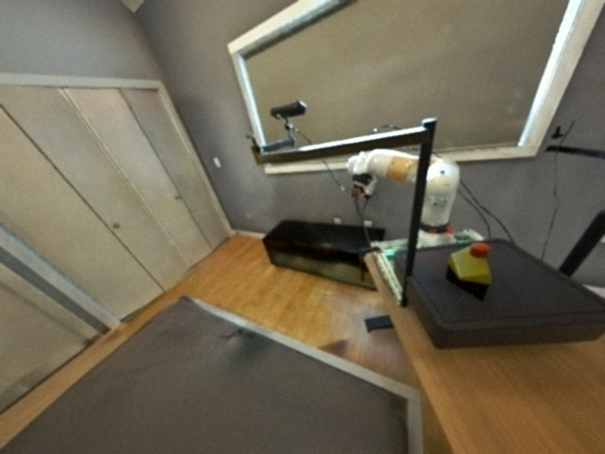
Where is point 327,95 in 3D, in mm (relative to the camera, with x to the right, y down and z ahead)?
(190, -1001, 1350)

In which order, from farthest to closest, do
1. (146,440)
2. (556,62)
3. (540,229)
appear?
(540,229), (556,62), (146,440)

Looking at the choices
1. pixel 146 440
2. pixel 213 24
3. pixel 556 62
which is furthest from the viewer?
pixel 213 24

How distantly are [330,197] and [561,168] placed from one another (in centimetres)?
142.6

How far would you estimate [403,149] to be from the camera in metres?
1.290

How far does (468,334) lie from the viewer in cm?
44.4

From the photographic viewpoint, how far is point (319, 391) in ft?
2.403

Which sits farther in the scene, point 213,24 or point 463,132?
point 213,24

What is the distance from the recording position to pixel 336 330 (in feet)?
4.531

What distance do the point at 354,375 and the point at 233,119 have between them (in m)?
2.285

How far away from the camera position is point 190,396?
795 millimetres

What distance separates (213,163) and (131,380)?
220.9cm

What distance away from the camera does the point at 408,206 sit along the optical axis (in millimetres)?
1499

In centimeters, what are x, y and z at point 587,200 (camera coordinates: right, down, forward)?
(164.3, -15.0, 102.5)

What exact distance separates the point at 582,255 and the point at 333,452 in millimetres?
977

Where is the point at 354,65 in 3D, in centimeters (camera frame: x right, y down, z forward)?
(35.2, -108.0, 119.1)

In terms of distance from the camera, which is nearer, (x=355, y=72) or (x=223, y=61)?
(x=355, y=72)

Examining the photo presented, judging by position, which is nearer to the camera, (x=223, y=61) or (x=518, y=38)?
(x=518, y=38)

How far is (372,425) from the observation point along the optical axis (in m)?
0.624

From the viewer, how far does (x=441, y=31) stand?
95.4cm

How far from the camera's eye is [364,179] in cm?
88.0

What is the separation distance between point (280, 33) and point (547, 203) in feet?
6.887

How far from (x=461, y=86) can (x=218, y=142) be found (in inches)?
86.99
